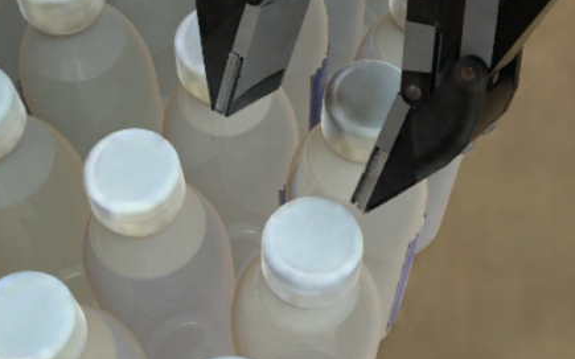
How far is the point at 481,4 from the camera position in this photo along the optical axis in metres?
0.216

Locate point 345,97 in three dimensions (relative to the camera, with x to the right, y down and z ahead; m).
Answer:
(0.020, -0.028, 0.312)

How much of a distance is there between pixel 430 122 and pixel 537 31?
0.378 meters

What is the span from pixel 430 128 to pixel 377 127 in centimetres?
7.5

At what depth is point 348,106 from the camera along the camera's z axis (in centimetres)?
31.0

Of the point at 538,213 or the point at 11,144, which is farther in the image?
the point at 538,213

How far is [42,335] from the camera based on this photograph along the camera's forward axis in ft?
0.894

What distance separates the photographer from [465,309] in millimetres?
492

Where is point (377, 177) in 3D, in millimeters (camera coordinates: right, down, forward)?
(24, -1, 247)

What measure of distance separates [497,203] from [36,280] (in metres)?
0.310

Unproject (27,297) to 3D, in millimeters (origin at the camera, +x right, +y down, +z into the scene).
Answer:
(-78, 36, 278)

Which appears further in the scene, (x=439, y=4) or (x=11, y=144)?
(x=11, y=144)

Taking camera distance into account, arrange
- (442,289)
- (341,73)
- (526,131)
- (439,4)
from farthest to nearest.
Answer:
(526,131), (442,289), (341,73), (439,4)

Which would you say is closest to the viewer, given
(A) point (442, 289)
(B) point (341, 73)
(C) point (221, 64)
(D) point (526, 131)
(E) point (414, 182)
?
(E) point (414, 182)

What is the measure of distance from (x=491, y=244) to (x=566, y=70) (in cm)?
13.0

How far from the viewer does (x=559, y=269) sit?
1.649 feet

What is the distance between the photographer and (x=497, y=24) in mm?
216

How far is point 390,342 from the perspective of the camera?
0.483 meters

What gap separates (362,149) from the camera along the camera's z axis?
313 millimetres

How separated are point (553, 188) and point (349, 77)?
25.0 cm

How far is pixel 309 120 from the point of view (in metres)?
0.440

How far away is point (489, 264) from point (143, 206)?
0.265 meters

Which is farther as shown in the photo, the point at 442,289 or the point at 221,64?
the point at 442,289
